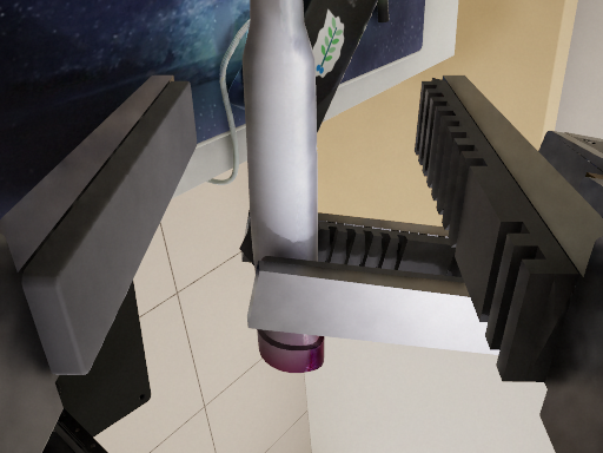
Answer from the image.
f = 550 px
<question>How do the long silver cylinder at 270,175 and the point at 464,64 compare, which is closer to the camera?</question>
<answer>the long silver cylinder at 270,175</answer>
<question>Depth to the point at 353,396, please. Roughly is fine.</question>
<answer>1.94 meters</answer>
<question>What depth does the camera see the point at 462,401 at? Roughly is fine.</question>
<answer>1.58 meters</answer>
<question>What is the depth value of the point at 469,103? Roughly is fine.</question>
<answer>0.08 meters</answer>
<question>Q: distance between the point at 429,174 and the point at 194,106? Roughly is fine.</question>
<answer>0.31 meters</answer>
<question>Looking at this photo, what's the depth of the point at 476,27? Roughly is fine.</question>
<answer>1.01 meters</answer>
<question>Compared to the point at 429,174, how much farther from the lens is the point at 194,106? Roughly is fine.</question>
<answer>0.29 meters</answer>
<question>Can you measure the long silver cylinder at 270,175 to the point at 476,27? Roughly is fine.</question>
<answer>1.04 meters</answer>
